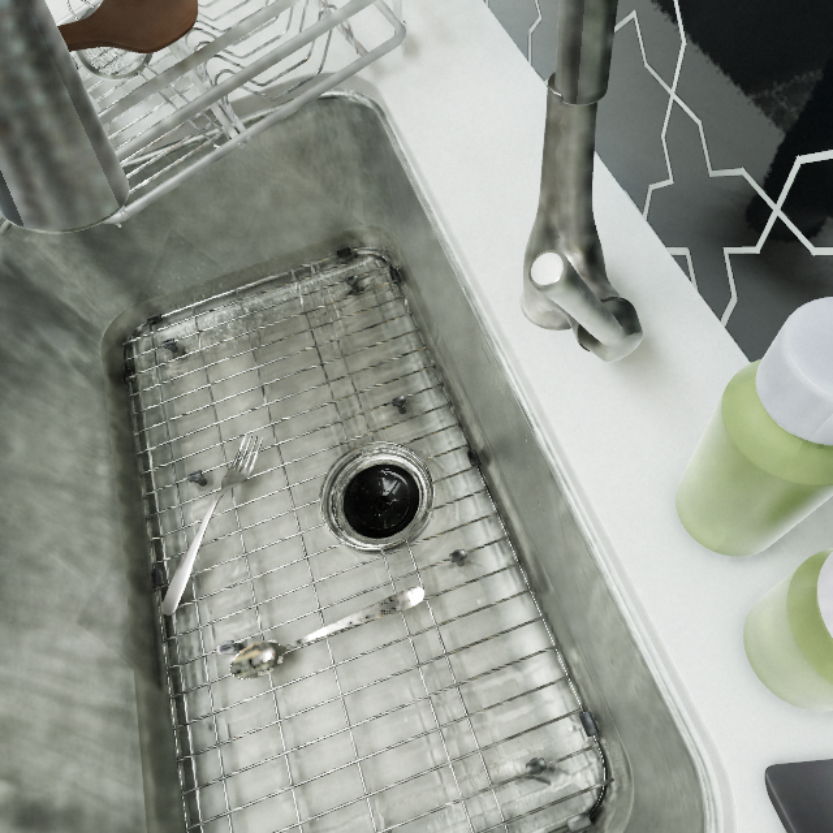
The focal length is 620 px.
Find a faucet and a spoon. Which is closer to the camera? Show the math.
Faucet: at (603, 324), depth ≈ 31.0 cm
Spoon: at (257, 667), depth ≈ 57.4 cm
Depths: 31.0 < 57.4
Closer to the camera: faucet
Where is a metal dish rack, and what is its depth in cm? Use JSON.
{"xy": [206, 54], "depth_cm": 48.2}
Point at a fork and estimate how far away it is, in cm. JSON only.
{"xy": [171, 607], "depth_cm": 61.5}
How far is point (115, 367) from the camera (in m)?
0.764
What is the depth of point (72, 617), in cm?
52.4
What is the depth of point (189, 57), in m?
0.480
